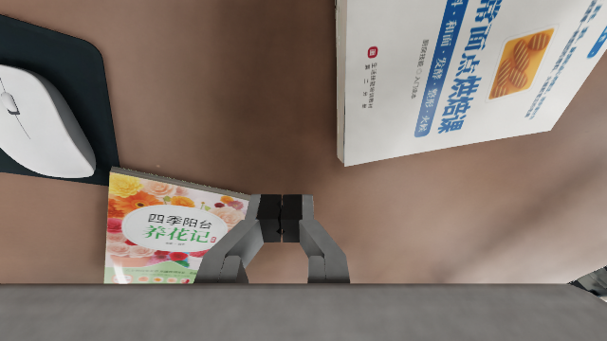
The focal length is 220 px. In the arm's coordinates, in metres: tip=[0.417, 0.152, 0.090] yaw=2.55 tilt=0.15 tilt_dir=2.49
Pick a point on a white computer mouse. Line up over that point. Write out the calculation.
White computer mouse: pixel (29, 118)
Where the gripper would land: (272, 94)
Offset right in the picture ≈ -0.201 m
Offset up in the picture ≈ 0.001 m
Picture right, in the arm's axes = (cos(yaw), sin(yaw)) = (cos(2.55), sin(2.55)) = (-0.830, 0.558)
Picture up, in the arm's axes = (-sin(yaw), cos(yaw)) = (-0.558, -0.830)
Move = offset right * picture right + offset up * picture up = -0.201 * (-0.830, 0.558) + 0.001 * (-0.558, -0.830) = (0.166, -0.113) m
New position = tip + move = (0.417, 0.152) + (0.166, -0.113) = (0.583, 0.039) m
Distance to move = sqrt(0.166^2 + (-0.113)^2) = 0.201 m
Lined up before moving (within 0.02 m)? 0.201 >= 0.02, so no
